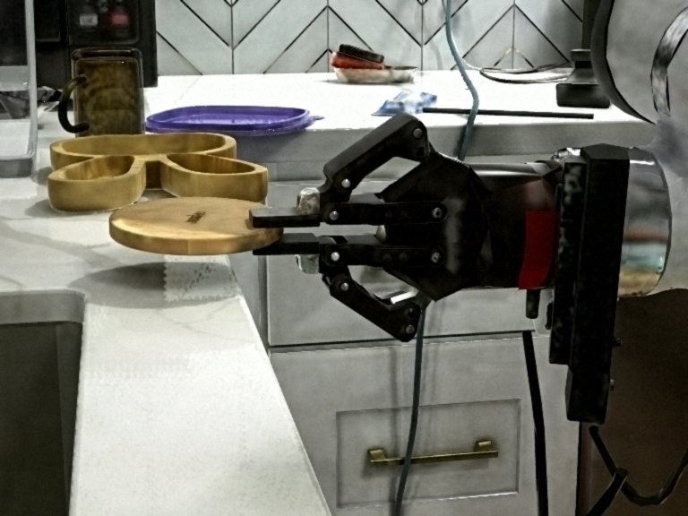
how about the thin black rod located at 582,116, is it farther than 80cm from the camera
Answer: yes
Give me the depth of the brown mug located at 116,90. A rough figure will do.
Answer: 121cm
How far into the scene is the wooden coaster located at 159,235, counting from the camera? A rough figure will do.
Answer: 66cm
